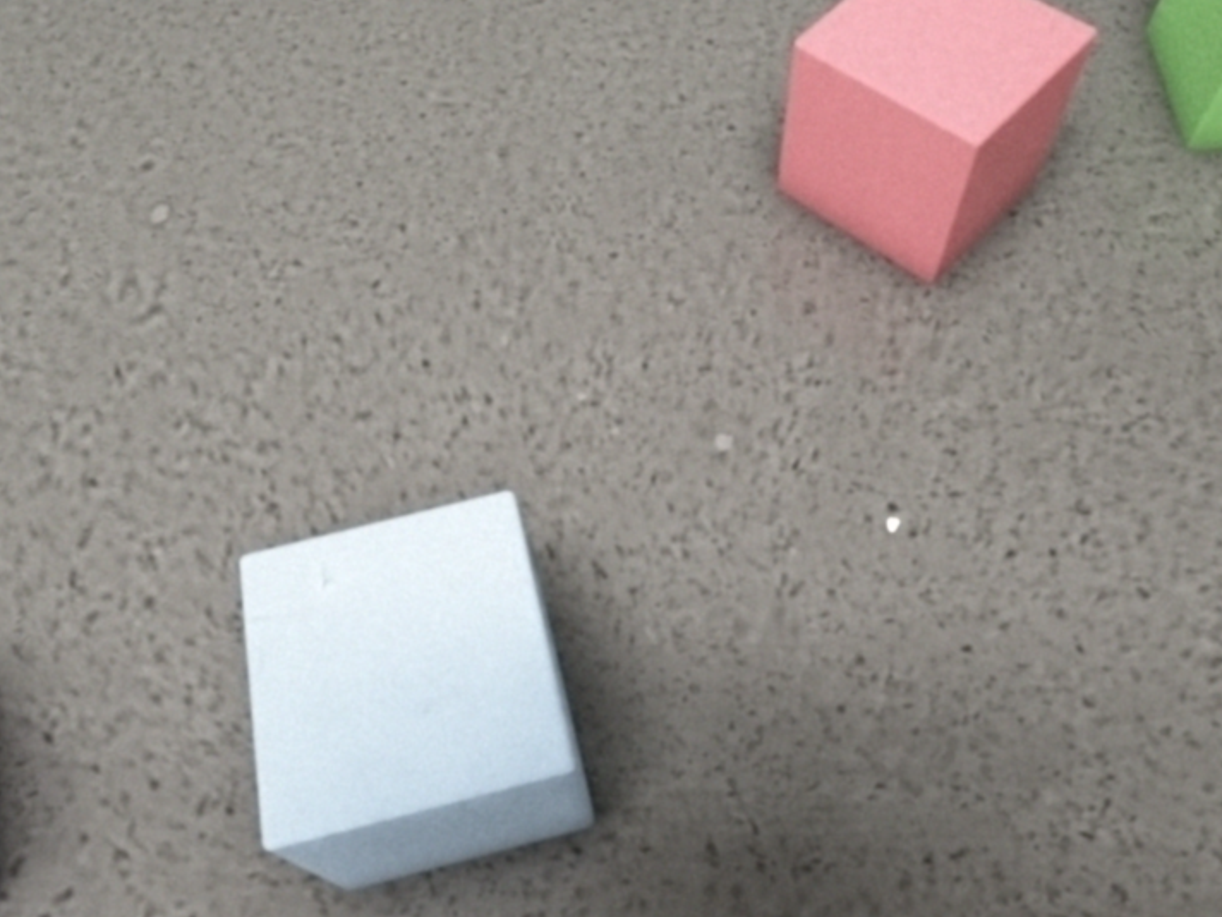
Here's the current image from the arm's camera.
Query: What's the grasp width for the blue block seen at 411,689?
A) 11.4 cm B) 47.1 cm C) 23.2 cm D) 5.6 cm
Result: D
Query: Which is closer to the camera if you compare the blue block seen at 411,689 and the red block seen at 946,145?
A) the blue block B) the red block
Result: A
